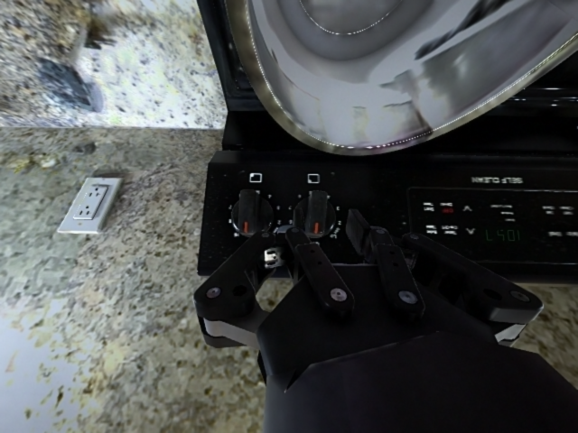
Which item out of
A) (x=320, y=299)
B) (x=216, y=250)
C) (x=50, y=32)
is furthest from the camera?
(x=50, y=32)

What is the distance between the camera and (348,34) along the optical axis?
0.239 metres

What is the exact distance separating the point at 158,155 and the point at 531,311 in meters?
0.533

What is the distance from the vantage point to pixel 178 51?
31.4 centimetres

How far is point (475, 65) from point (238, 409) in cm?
42.5

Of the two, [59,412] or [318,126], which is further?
[59,412]

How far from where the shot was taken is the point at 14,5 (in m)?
0.268

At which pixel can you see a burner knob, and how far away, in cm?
(255, 208), 20.3 cm

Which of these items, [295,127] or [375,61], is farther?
[375,61]

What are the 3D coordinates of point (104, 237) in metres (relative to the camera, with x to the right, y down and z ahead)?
(-0.321, 0.037, 0.338)

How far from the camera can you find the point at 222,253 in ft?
0.754

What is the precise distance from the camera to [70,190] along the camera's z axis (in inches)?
14.89

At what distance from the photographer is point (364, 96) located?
214mm

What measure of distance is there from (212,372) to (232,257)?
0.257m

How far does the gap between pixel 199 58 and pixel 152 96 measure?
136mm

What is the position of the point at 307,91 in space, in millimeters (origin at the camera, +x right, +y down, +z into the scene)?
(19, -127, 197)

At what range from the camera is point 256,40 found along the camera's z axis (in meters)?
0.116

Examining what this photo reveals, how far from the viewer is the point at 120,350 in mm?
268
